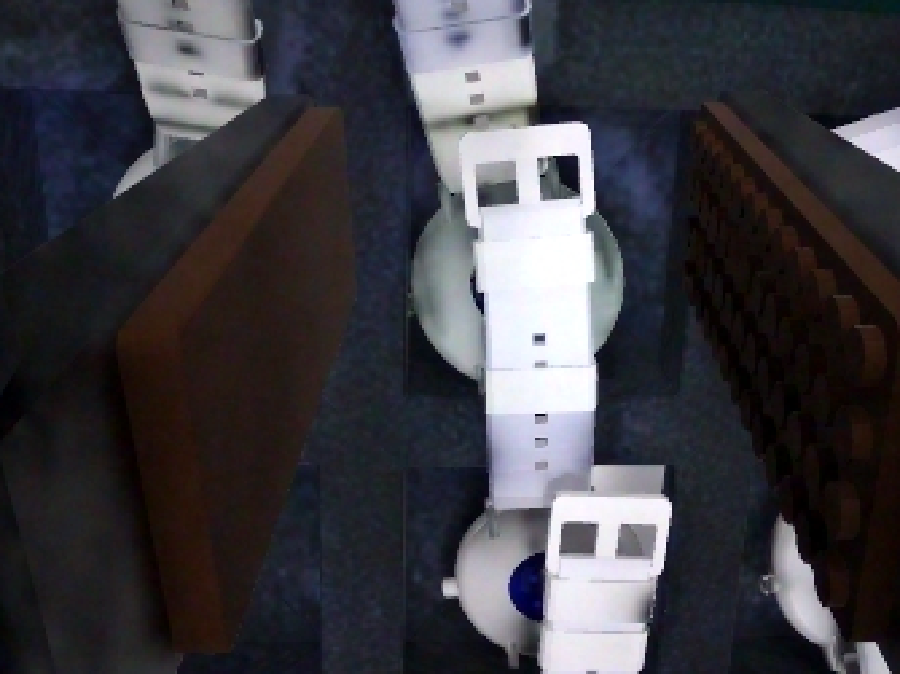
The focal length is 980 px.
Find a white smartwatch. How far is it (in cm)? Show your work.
Position in the image: (613, 627)
Endpoints: (543, 617), (647, 628)
Span in the image = √((647 - 543)² + (628 - 617)²) = 105 px
Real span ≈ 2.3 cm
Distance from the camera = focal length · real span / span in the image = 980 · 2.3 / 105 = 21.5 cm
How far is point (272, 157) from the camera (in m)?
0.077
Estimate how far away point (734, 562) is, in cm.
22.3
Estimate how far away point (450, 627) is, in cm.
24.7
